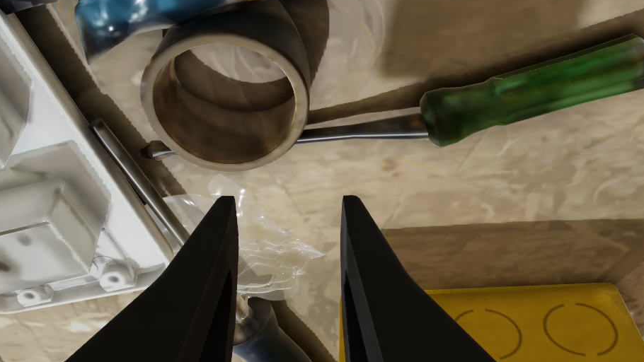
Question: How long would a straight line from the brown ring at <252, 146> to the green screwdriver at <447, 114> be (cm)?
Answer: 5cm

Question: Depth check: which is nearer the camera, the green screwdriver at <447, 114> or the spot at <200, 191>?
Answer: the green screwdriver at <447, 114>

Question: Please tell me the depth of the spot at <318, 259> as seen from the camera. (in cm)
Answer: 24cm

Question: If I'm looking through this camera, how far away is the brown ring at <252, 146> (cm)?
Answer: 18cm

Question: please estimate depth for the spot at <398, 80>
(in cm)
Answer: 19cm

